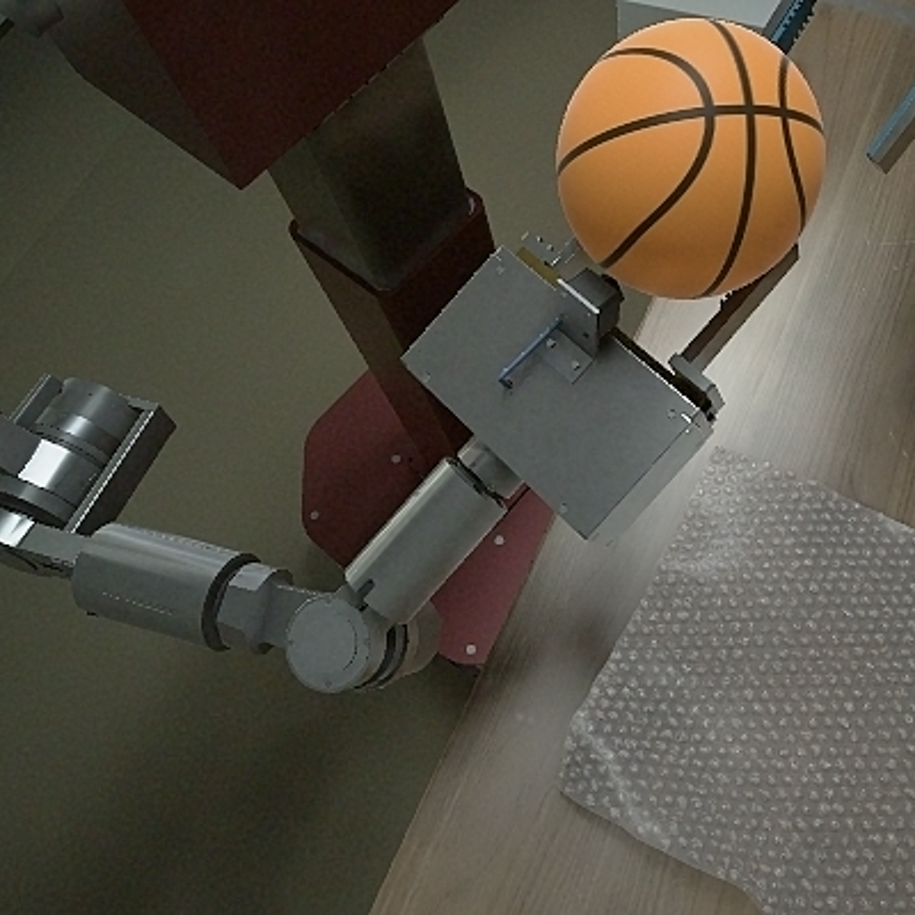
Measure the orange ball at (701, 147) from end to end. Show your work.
Actual size ≈ 11.4 cm
Edges: (591, 258), (790, 59)
Size in the image = √((790 − 591)² + (258 − 59)²) = 281 px
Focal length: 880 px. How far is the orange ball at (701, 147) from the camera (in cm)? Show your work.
Distance = focal length × actual size / size in the image = 880 × 11.4 / 281 = 35.7 cm
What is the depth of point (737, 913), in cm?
54.5
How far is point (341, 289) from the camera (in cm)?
82.9
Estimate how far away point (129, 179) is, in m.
2.002
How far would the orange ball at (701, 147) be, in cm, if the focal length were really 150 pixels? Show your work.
Distance = focal length × actual size / size in the image = 150 × 11.4 / 281 = 6.1 cm
